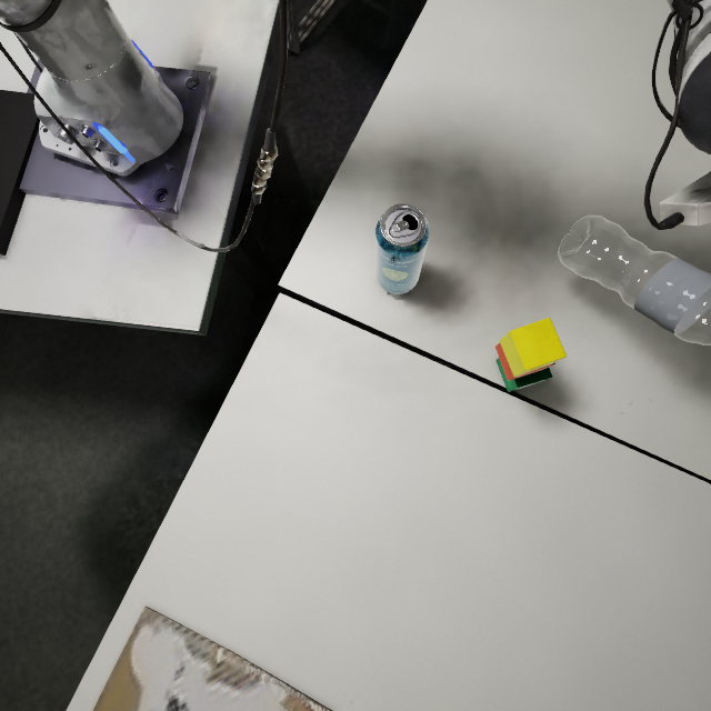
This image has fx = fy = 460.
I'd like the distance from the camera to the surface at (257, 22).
791 millimetres
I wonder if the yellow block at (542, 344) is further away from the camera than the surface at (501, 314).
no
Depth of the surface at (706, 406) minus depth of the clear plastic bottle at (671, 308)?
139 millimetres
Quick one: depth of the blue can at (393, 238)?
544 millimetres
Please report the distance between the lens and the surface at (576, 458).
643 millimetres
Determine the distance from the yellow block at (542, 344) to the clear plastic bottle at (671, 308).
143 millimetres
